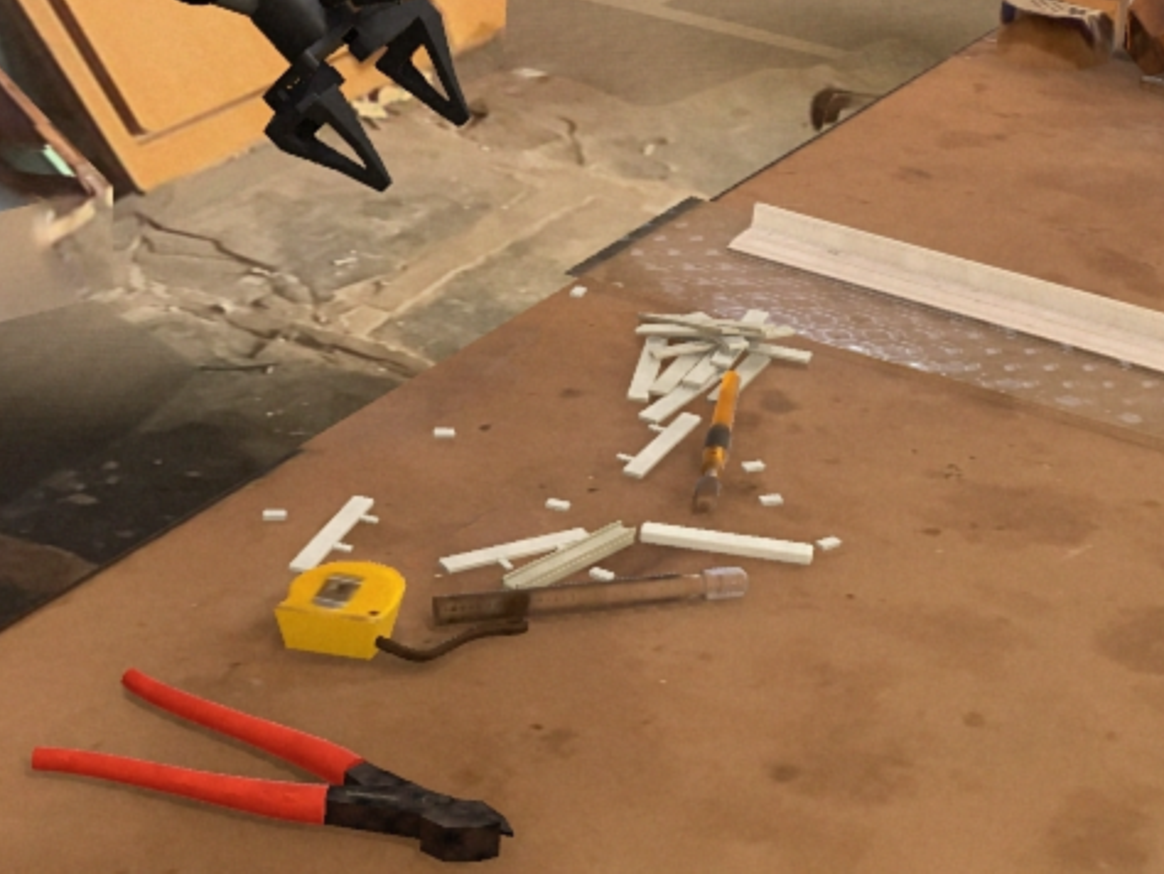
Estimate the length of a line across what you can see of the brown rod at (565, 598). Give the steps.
Actual span ≈ 16.6 cm
Edge pixels: (432, 612), (748, 581)
Span in the image = √((748 − 432)² + (612 − 581)²) = 318 px
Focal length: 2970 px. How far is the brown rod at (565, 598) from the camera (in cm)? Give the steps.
Depth = focal length × actual span / span in the image = 2970 × 16.6 / 318 = 155.0 cm
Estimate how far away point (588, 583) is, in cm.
150.7
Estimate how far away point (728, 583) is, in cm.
152.4
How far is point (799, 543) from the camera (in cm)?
157.7
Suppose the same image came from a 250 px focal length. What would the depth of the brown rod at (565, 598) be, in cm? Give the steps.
Depth = focal length × actual span / span in the image = 250 × 16.6 / 318 = 13.1 cm
